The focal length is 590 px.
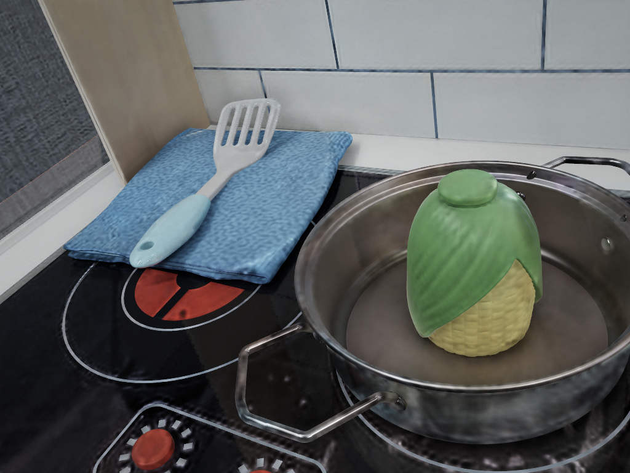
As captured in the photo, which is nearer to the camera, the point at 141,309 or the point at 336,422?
the point at 336,422

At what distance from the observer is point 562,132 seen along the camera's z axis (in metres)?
0.266

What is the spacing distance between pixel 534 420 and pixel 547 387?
1.3 centimetres

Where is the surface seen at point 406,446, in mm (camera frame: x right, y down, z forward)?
(24, 56, 158)

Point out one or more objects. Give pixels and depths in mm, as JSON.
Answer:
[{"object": "spatula", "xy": [231, 162], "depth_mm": 297}]

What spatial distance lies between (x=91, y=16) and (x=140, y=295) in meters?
0.140

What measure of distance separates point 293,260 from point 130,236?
7.9cm

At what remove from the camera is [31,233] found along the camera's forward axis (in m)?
0.301

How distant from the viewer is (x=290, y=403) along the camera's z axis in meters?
0.177

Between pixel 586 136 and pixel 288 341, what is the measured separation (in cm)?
16.4

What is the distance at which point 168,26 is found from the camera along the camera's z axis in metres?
0.324

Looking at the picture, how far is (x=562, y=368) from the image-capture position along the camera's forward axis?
166 millimetres

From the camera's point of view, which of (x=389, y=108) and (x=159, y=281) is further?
(x=389, y=108)

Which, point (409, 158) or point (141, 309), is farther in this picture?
point (409, 158)

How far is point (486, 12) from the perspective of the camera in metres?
0.250

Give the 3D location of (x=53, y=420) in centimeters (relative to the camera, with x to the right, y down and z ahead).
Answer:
(-8.4, 5.9, 19.0)

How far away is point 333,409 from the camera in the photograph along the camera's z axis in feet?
0.563

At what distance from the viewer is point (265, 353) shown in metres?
0.195
